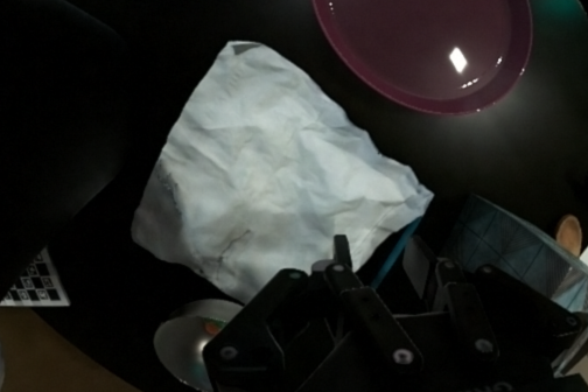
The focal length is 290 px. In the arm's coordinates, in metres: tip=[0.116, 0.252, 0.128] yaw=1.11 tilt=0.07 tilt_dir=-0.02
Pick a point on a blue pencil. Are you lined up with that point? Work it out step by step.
Blue pencil: at (382, 272)
Going straight down, the gripper lands at: (357, 211)
Gap right in the picture ≈ 0.030 m
Gap up in the picture ≈ -0.063 m
Picture right, in the arm's axes = (cos(yaw), sin(yaw)) = (cos(1.11), sin(1.11)) = (0.445, 0.896)
Picture up, in the arm's axes = (-sin(yaw), cos(yaw)) = (-0.896, 0.445)
Move = gap right × picture right + gap up × picture up = 0.030 × (0.445, 0.896) + (-0.063) × (-0.896, 0.445) = (0.070, -0.001) m
New position = tip + move = (0.116, 0.252) + (0.070, -0.001) = (0.186, 0.251) m
Length of the move = √(0.070² + (-0.001)²) = 0.070 m
Lined up (within 0.02 m)? 0.070 ≥ 0.02, so no
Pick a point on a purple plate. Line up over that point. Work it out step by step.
Purple plate: at (378, 8)
Going straight down, the gripper lands at: (357, 211)
Gap right in the picture ≈ 0.013 m
Gap up in the picture ≈ 0.159 m
Picture right, in the arm's axes = (cos(yaw), sin(yaw)) = (cos(1.11), sin(1.11)) = (0.445, 0.896)
Picture up, in the arm's axes = (-sin(yaw), cos(yaw)) = (-0.896, 0.445)
Move = gap right × picture right + gap up × picture up = 0.013 × (0.445, 0.896) + 0.159 × (-0.896, 0.445) = (-0.137, 0.082) m
New position = tip + move = (0.116, 0.252) + (-0.137, 0.082) = (-0.021, 0.334) m
Length of the move = √((-0.137)² + 0.082²) = 0.160 m
Already lined up (within 0.02 m)? 0.160 ≥ 0.02, so no
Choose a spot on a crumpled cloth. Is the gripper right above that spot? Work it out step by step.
Crumpled cloth: at (223, 214)
Going straight down, the gripper lands at: (357, 211)
Gap right in the picture ≈ -0.107 m
Gap up in the picture ≈ -0.005 m
Picture right, in the arm's axes = (cos(yaw), sin(yaw)) = (cos(1.11), sin(1.11)) = (0.445, 0.896)
Picture up, in the arm's axes = (-sin(yaw), cos(yaw)) = (-0.896, 0.445)
Move = gap right × picture right + gap up × picture up = -0.107 × (0.445, 0.896) + (-0.005) × (-0.896, 0.445) = (-0.043, -0.098) m
New position = tip + move = (0.116, 0.252) + (-0.043, -0.098) = (0.073, 0.154) m
Length of the move = √((-0.043)² + (-0.098)²) = 0.107 m
Lined up (within 0.02 m)? 0.107 ≥ 0.02, so no
